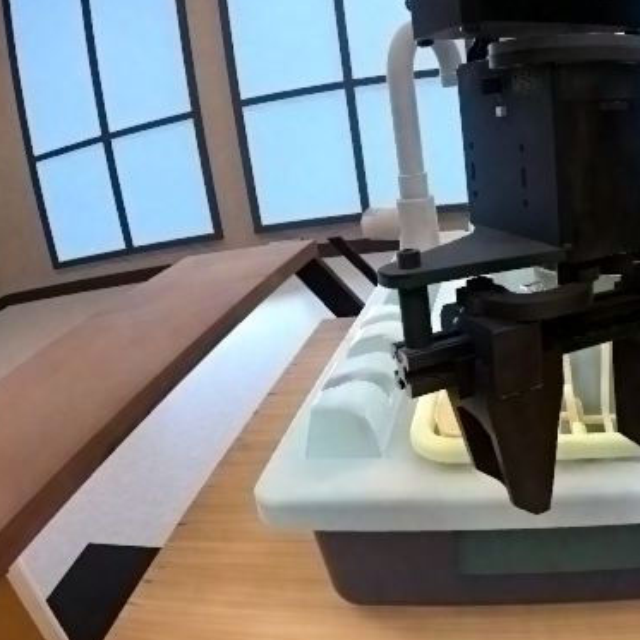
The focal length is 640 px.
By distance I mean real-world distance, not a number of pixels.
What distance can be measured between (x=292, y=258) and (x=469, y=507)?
0.417 metres

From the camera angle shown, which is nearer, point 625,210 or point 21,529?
point 625,210

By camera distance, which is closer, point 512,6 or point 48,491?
point 512,6

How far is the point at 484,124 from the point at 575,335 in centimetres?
5.6

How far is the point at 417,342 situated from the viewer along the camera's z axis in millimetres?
132

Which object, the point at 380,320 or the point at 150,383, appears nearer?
the point at 380,320

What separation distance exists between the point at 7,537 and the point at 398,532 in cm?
16.5

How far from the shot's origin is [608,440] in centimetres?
19.3

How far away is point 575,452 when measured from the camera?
0.197m

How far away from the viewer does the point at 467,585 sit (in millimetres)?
238

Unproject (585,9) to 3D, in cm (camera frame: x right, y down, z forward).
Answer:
(5.0, -6.4, 11.0)

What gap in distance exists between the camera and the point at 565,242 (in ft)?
0.417

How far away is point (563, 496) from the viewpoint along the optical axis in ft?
0.601

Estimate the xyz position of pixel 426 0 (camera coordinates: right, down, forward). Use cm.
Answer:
(1.9, -6.7, 12.0)

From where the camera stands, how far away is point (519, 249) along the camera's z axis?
131 millimetres

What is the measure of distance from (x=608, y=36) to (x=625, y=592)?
0.212 meters

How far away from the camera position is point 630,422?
163 mm

